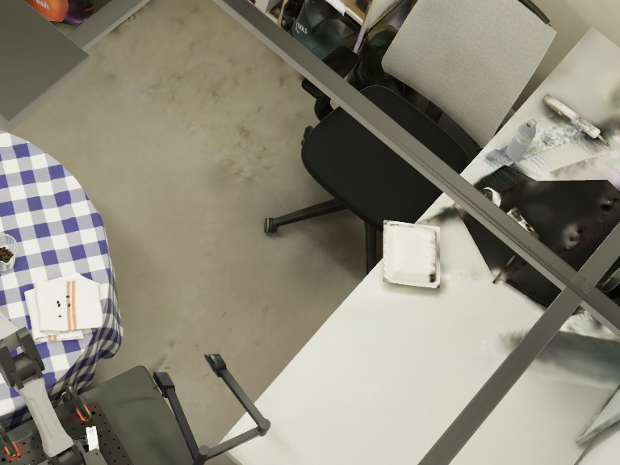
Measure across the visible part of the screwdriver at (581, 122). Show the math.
Physical size: about 23.3 cm
Edges: (544, 96), (604, 139)
Apparent size = sqrt((604 - 544)^2 + (139 - 96)^2) = 74 px
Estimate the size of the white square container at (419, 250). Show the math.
Physical size: about 16.8 cm
Edges: (383, 253), (439, 254)
Apparent size = sqrt((439 - 383)^2 + (254 - 253)^2) = 56 px
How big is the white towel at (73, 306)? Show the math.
Physical size: about 18.9 cm
Edges: (29, 315), (100, 301)
Apparent size = sqrt((100 - 29)^2 + (315 - 301)^2) = 72 px
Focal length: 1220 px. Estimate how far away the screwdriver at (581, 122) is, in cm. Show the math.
Distance = focal length * physical size / apparent size = 1220 * 23.3 / 74 = 384.1 cm
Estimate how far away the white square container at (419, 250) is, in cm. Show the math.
Distance = focal length * physical size / apparent size = 1220 * 16.8 / 56 = 366.0 cm
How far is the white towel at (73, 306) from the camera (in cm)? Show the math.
Distance = focal length * physical size / apparent size = 1220 * 18.9 / 72 = 320.2 cm
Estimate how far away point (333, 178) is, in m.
3.968
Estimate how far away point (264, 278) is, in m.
4.276
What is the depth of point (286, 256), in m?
4.329
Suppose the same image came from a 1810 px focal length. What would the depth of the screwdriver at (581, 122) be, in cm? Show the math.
Distance = focal length * physical size / apparent size = 1810 * 23.3 / 74 = 569.9 cm
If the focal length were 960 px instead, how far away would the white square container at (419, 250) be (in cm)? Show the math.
Distance = focal length * physical size / apparent size = 960 * 16.8 / 56 = 288.0 cm
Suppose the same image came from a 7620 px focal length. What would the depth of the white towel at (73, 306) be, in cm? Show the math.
Distance = focal length * physical size / apparent size = 7620 * 18.9 / 72 = 2000.2 cm
